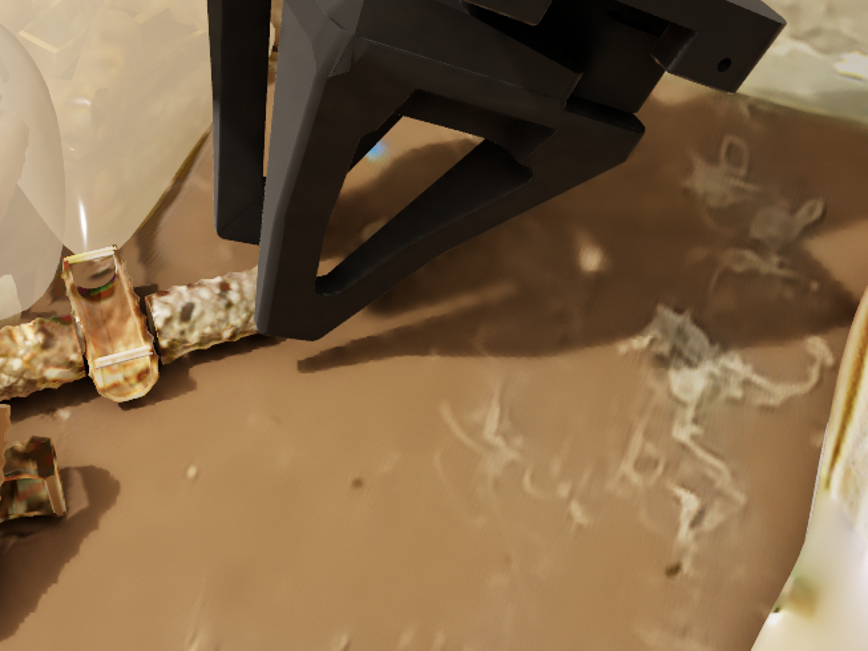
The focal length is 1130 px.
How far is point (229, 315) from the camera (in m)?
0.236
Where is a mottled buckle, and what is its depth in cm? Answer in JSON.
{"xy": [172, 308], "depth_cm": 23.2}
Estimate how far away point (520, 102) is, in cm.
18.2
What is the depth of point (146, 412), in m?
0.231
